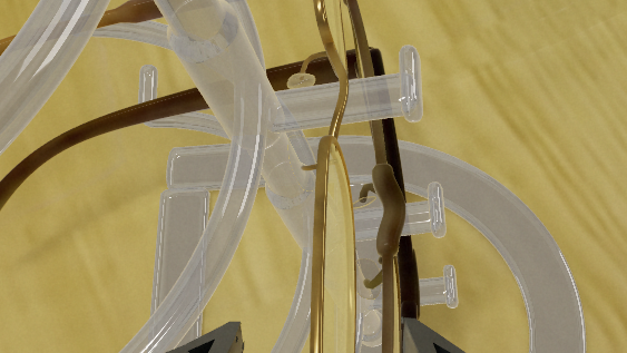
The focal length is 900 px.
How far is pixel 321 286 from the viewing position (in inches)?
4.99

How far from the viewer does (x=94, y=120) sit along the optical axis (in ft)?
0.913

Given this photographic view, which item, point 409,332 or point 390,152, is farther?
point 390,152

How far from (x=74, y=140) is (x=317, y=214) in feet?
0.553

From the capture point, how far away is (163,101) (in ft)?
0.908

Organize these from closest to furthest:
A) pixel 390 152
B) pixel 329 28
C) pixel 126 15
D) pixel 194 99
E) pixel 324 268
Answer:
pixel 324 268 < pixel 329 28 < pixel 126 15 < pixel 390 152 < pixel 194 99

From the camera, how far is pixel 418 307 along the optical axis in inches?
9.54

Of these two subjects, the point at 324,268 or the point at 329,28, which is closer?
the point at 324,268

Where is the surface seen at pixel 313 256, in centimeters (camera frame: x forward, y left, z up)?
(12.9, 0.0, -1.1)

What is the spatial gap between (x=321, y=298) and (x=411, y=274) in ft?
0.401

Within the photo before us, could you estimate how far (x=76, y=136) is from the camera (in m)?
0.280

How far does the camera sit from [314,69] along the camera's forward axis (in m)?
0.274

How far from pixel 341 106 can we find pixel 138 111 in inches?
5.76

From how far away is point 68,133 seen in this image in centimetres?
27.9

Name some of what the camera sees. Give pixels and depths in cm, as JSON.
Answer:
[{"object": "thin gold wire frame glasses", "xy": [324, 180], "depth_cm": 13.4}, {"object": "brown plastic frame glasses", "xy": [75, 135], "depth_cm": 27.9}, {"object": "brown slim frame glasses", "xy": [389, 238], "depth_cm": 19.2}]

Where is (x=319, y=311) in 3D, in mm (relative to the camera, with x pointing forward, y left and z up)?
(126, -1, -19)

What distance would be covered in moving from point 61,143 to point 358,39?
0.364 ft

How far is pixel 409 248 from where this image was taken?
0.805 feet
